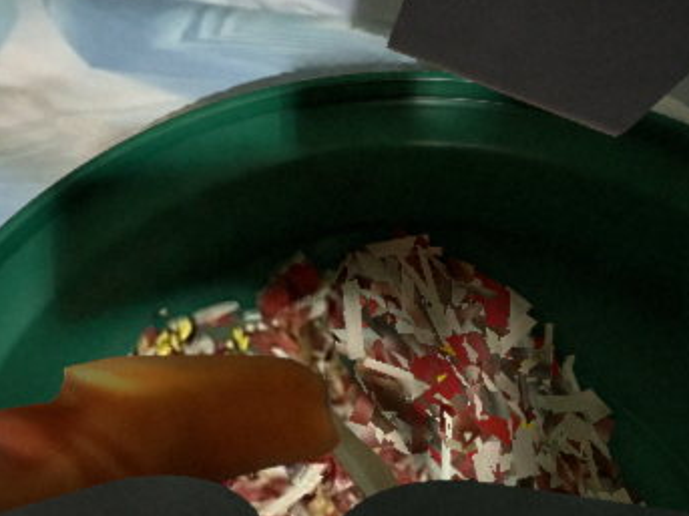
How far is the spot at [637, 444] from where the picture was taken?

~29.2 centimeters

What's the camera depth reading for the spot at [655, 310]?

~32.4 centimeters

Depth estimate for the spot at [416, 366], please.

~29.3 centimeters

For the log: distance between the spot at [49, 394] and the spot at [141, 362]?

~17.4 centimeters

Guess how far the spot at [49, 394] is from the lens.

~28.7 centimeters

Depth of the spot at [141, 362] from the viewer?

~13.3 centimeters

